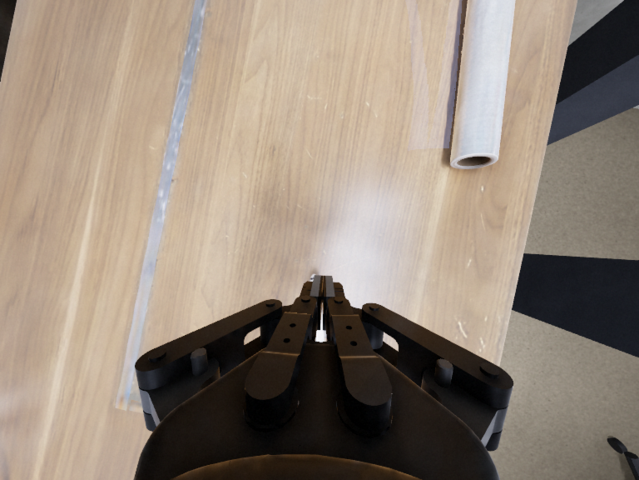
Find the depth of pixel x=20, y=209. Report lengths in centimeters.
28.5 centimeters
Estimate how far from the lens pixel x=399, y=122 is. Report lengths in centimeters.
25.9 centimeters
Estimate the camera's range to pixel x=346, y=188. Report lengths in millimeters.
262 millimeters
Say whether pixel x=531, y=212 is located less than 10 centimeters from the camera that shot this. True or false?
false
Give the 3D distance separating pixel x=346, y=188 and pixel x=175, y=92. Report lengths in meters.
0.263 meters
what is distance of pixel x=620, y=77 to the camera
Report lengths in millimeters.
398 millimeters
